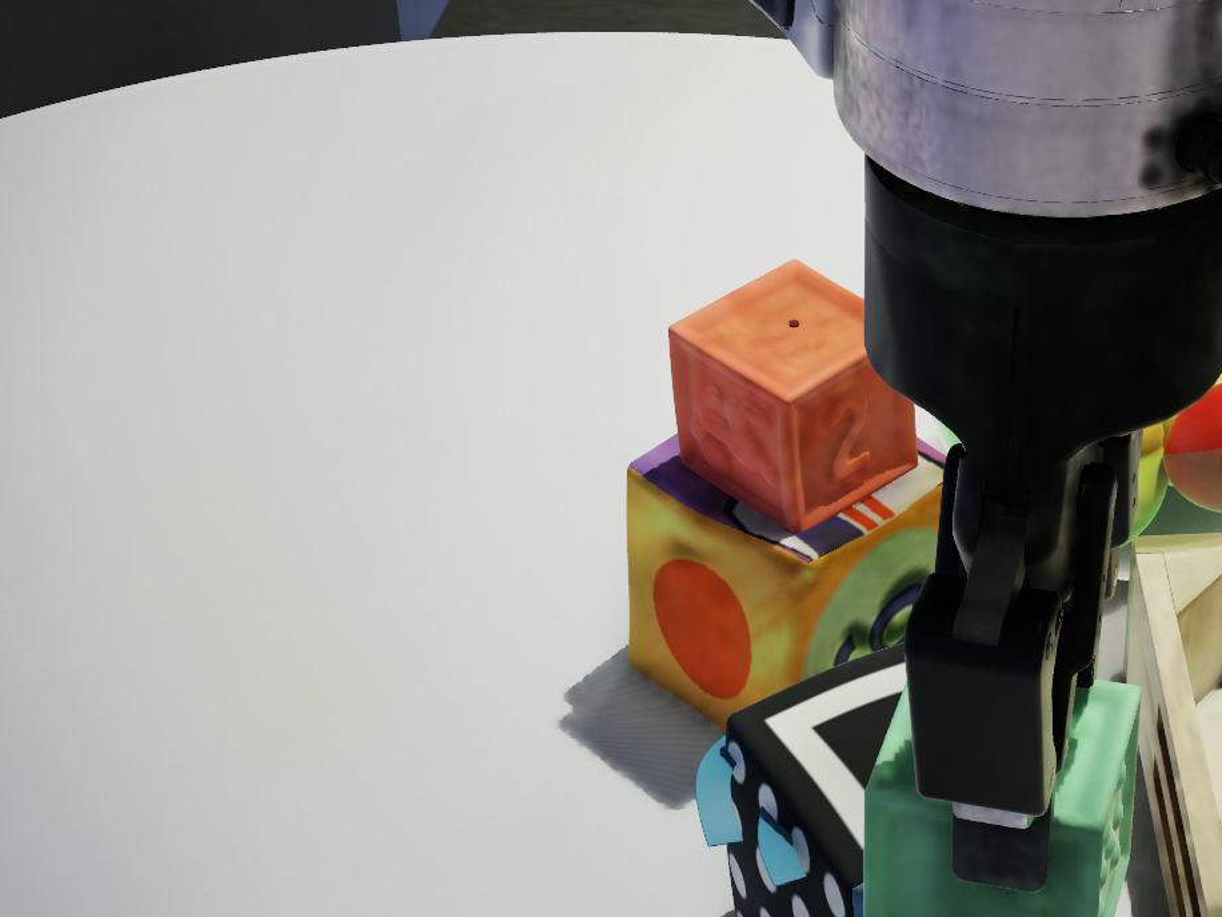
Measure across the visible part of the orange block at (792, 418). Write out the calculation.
Actual span ≈ 7.4 cm
Edge pixels: (726, 295), (842, 511)
Span in the image = √((842 - 726)² + (511 - 295)²) = 245 px
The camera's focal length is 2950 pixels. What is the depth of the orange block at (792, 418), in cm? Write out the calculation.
Depth = focal length × actual span / span in the image = 2950 × 7.4 / 245 = 89.1 cm
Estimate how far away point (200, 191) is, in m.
1.190
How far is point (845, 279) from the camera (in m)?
1.131
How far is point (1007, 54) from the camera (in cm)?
51.4
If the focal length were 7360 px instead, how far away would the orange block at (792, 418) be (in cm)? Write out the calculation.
Depth = focal length × actual span / span in the image = 7360 × 7.4 / 245 = 222.3 cm
